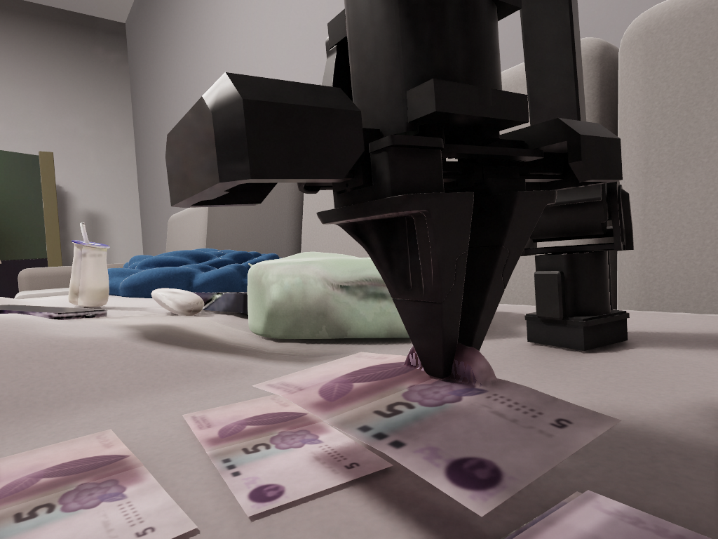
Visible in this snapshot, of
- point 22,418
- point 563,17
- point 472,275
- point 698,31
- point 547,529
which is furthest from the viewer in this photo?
point 698,31

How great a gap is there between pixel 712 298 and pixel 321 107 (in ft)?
2.053

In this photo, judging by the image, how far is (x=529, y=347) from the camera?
41.1 cm

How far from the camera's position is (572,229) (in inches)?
14.92

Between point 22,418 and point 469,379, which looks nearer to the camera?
point 469,379

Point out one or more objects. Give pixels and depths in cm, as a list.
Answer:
- purple banknote (469, 449): 12.6 cm
- drink cup (85, 295): 67.1 cm

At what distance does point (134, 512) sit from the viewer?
168mm

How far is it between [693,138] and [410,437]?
0.646 m

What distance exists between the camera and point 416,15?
148 mm

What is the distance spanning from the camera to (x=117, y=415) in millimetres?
288

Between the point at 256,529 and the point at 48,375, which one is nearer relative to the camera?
the point at 256,529

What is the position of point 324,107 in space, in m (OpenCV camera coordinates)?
(-0.009, -0.041, 0.116)

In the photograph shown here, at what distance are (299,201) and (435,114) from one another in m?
1.340

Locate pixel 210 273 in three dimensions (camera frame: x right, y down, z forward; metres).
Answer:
(-0.353, 0.009, 1.070)

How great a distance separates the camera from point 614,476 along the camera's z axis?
17.5 centimetres

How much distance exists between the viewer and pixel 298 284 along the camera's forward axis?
0.485 meters

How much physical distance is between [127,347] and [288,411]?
0.618 ft

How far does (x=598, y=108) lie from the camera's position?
702 millimetres
